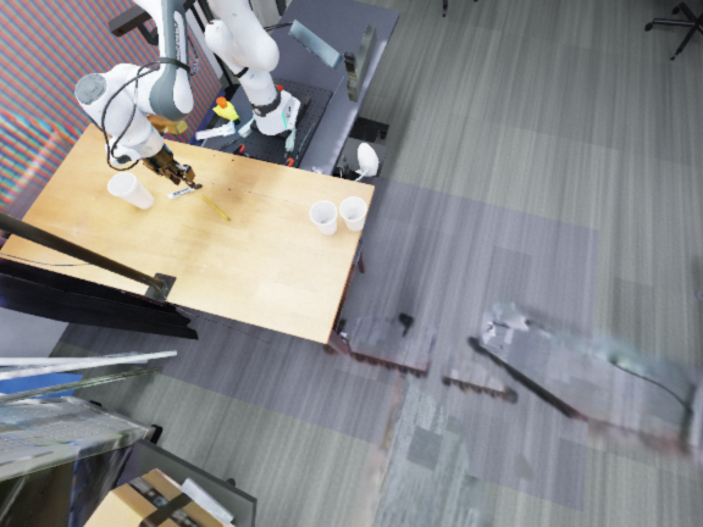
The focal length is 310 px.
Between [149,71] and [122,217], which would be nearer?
[149,71]

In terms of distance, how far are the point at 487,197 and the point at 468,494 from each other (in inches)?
68.64

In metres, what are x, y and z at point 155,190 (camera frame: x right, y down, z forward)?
(-0.711, -0.269, 1.243)

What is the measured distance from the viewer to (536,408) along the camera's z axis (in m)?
1.621

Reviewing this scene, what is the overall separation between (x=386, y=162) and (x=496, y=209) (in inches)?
32.61

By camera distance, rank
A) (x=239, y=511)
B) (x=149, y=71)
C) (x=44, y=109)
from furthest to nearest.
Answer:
1. (x=44, y=109)
2. (x=239, y=511)
3. (x=149, y=71)

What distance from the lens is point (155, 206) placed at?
1.219 m

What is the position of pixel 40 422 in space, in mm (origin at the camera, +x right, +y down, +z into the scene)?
(-1223, 639, 1383)

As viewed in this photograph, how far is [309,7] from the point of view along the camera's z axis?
171.8 cm

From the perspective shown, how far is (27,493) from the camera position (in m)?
1.144

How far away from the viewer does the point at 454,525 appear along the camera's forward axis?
1494 mm

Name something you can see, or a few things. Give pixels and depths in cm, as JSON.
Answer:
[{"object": "white cup", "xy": [327, 210], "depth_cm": 108.4}]

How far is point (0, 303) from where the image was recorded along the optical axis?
4.300ft

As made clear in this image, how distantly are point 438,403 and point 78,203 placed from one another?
1.827 metres

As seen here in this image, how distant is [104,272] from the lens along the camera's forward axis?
3.761 ft

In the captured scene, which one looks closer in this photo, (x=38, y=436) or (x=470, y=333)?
(x=38, y=436)

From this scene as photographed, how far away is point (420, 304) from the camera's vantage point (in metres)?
1.870

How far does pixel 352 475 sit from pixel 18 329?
1.871m
